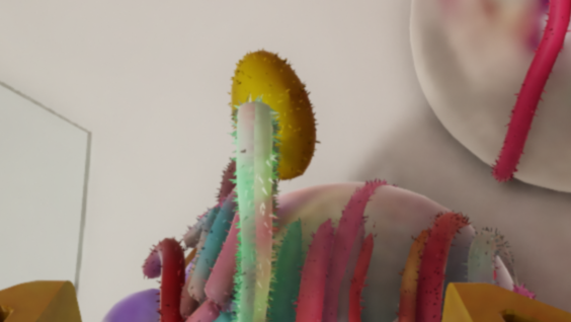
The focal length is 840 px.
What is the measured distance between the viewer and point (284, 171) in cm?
16.5

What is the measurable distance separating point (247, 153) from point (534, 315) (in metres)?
0.04

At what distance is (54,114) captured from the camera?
0.27m

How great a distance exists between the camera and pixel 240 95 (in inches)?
6.59

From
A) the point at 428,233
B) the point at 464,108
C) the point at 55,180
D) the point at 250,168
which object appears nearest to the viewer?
the point at 250,168

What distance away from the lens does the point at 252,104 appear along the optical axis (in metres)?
0.10

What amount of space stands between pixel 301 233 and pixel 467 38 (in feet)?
0.22

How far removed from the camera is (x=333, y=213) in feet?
0.53

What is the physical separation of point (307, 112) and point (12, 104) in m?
0.14

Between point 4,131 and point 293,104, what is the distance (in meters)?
0.14

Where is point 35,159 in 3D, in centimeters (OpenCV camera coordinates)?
(-7.8, 0.0, 26.5)

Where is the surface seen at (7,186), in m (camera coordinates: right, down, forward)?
(-0.088, 0.008, 0.267)

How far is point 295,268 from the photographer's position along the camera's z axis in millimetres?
152

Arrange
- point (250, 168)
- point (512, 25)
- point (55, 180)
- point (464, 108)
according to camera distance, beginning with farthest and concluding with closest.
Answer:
point (55, 180), point (464, 108), point (512, 25), point (250, 168)

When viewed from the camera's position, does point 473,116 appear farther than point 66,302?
Yes

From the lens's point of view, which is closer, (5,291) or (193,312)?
(5,291)

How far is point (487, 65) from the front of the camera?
0.621 feet

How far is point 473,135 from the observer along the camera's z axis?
20.6cm

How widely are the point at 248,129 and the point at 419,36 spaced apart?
0.12 metres

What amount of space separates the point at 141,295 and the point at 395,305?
0.05 meters

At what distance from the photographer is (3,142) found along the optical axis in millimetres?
270

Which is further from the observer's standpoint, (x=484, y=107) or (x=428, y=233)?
(x=484, y=107)

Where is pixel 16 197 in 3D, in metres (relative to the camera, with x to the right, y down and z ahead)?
(-0.084, 0.012, 0.265)
